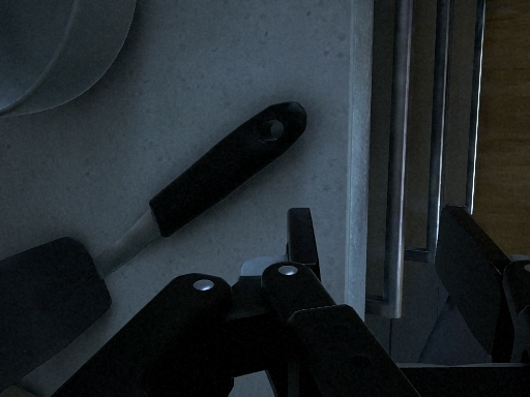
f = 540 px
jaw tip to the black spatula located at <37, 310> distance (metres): 0.29
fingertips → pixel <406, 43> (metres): 0.21
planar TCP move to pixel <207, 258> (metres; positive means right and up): [-0.07, -0.08]
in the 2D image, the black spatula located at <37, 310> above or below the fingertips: below
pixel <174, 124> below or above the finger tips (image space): above
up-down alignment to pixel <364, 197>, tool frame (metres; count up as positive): -0.04
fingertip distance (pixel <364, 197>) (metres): 0.16
